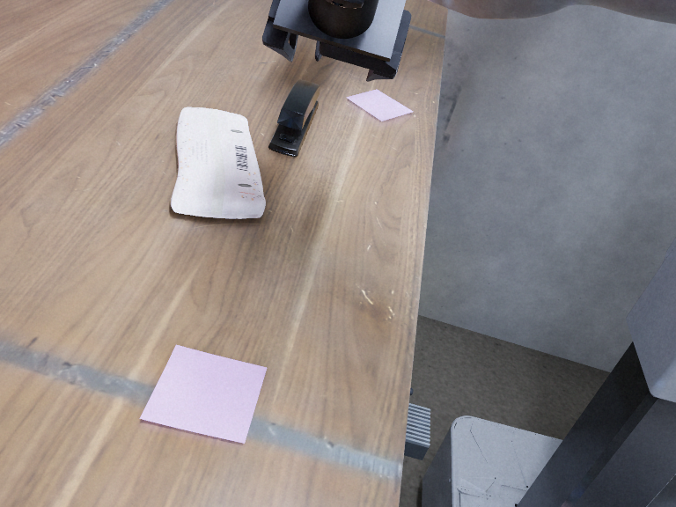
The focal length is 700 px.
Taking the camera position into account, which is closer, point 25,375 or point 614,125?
point 25,375

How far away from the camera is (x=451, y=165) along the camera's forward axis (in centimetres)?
177.7

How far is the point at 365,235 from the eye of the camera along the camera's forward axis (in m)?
0.771

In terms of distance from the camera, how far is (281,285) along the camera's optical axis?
66.9cm

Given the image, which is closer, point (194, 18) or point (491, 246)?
point (194, 18)

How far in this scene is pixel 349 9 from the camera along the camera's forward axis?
0.543 metres

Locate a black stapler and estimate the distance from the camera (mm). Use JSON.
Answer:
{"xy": [299, 103], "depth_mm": 855}

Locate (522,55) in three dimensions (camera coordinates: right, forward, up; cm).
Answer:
(42.3, 159.3, 45.5)

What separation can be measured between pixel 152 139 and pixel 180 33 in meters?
0.329

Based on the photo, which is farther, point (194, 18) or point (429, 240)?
point (429, 240)

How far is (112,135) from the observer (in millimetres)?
800

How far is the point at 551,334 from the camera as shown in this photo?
2031 mm

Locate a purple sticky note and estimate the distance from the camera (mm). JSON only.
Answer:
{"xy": [229, 395], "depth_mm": 548}

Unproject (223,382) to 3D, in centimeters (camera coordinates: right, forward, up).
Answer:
(-9.1, 55.7, -10.2)

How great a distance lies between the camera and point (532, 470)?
4.542 ft

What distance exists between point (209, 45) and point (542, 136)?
0.941 m

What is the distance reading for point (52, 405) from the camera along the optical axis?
0.505 m

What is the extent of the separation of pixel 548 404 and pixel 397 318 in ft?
4.530

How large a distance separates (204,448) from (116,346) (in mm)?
118
